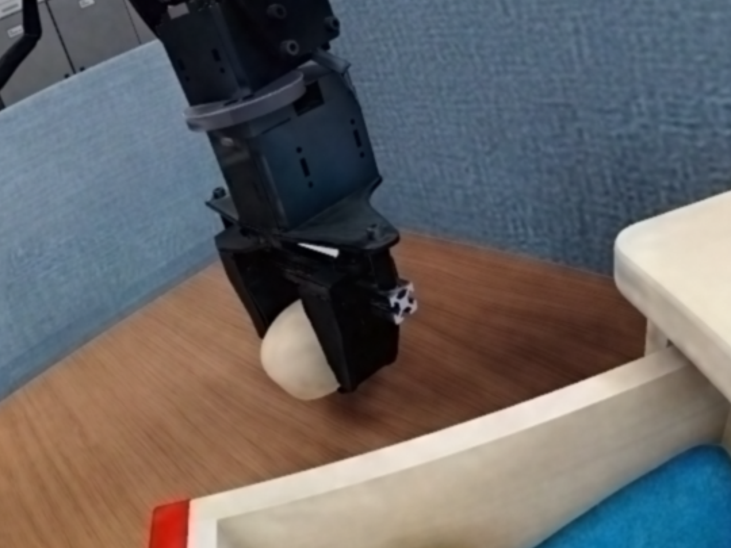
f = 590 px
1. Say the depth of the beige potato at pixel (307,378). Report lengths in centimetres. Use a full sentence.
As far as I can tell, the beige potato at pixel (307,378) is 20.4 cm from the camera.
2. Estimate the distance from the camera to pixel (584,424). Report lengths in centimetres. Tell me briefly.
In camera coordinates, pixel (584,424) has a depth of 9.5 cm.
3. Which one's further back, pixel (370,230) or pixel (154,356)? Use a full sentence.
Of pixel (370,230) and pixel (154,356), the more remote from the camera is pixel (154,356).
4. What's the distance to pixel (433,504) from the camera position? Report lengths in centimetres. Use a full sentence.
In this image, the depth of pixel (433,504) is roughly 9.7 cm.
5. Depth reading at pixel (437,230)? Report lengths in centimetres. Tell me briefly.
The distance from the camera to pixel (437,230) is 35.9 cm.
